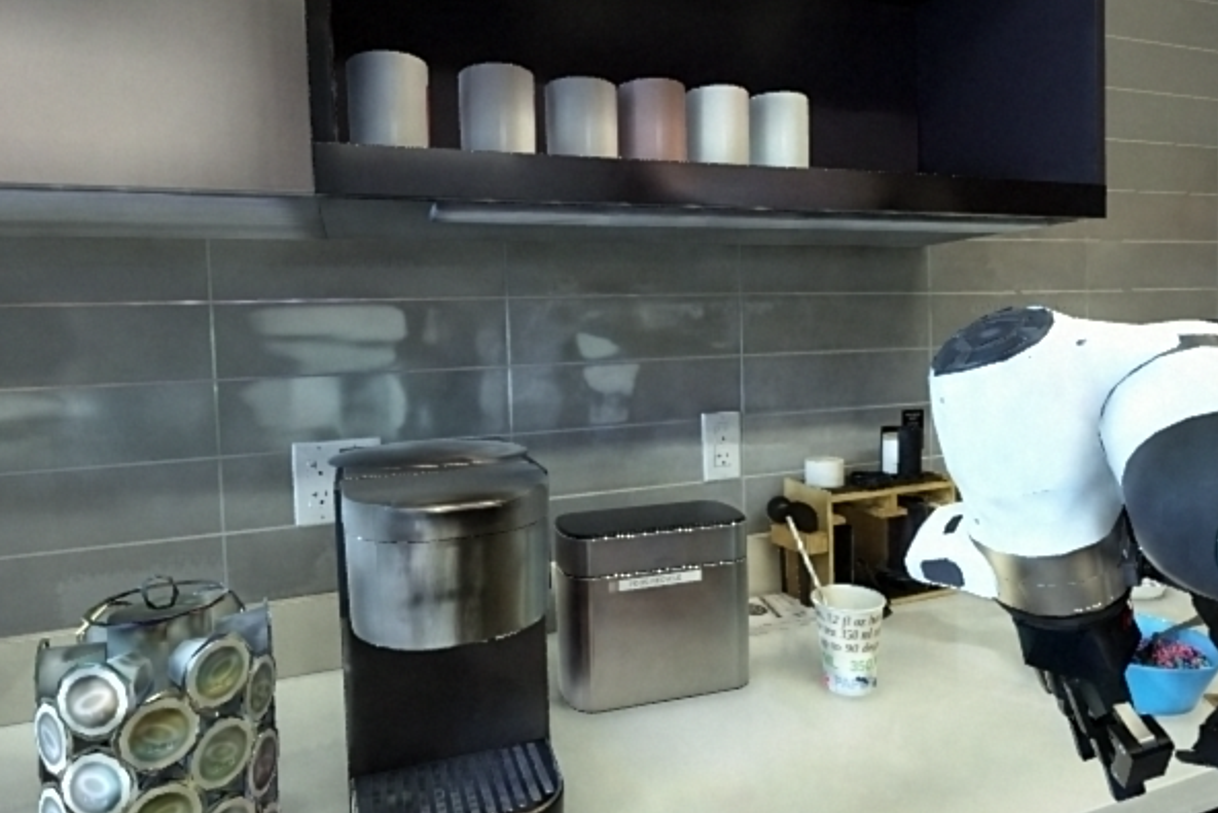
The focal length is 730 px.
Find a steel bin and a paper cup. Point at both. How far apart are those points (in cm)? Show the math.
Steel bin: at (638, 628), depth ≈ 88.1 cm
Paper cup: at (850, 630), depth ≈ 88.1 cm
Gap across the image ≈ 25.7 cm
Depth gap = 88.1 - 88.1 = 0.0 cm
Distance = √(gap across the image² + depth gap²) = √(25.7² + 0.0²) = 25.7 cm
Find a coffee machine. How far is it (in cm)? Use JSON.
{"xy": [486, 583], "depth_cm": 60.1}
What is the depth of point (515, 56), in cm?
106.0
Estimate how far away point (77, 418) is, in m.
0.92
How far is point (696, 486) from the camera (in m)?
1.21
